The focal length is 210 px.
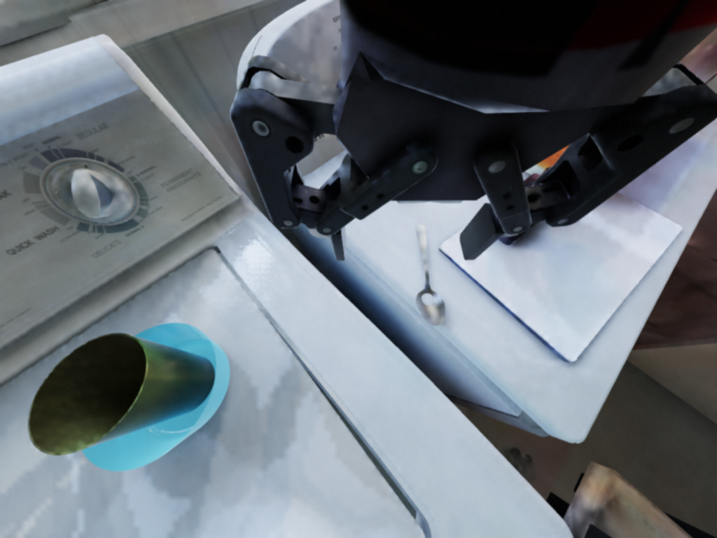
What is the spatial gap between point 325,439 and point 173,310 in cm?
25.4

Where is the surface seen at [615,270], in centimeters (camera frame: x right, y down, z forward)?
(34.3, 0.1, 28.4)

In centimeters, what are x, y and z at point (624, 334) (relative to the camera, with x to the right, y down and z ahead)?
(31.7, 7.8, 25.3)

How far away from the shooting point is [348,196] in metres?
0.09

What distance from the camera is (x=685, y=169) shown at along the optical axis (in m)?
0.36

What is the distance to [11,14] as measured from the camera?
0.27m

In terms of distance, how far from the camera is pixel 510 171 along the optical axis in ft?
0.24

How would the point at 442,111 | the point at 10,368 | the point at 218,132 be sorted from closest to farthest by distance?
the point at 442,111 → the point at 10,368 → the point at 218,132

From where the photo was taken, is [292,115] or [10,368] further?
[10,368]

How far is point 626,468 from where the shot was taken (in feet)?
2.88

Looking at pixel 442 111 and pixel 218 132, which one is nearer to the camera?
pixel 442 111

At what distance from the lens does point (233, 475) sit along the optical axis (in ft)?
0.68

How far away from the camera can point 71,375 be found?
0.553 ft

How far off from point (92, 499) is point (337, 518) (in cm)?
23.3

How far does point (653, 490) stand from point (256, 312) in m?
1.65

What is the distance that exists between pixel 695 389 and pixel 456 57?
174.4 centimetres

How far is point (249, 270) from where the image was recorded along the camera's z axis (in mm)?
311
